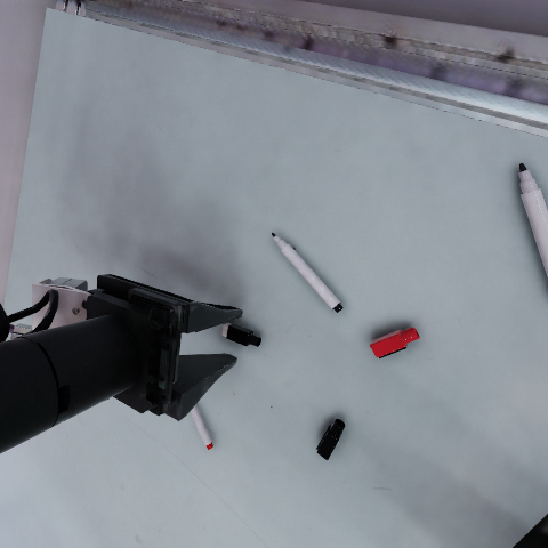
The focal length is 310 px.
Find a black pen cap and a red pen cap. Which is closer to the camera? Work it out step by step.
Black pen cap: pixel (236, 333), depth ≈ 29.1 cm
Red pen cap: pixel (392, 340), depth ≈ 22.3 cm
Comparison: 22.3 < 29.1
Answer: red pen cap
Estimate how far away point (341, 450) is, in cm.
26.4
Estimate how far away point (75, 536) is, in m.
0.51
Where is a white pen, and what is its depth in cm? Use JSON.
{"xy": [531, 188], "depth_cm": 18.2}
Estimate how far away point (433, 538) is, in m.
0.23
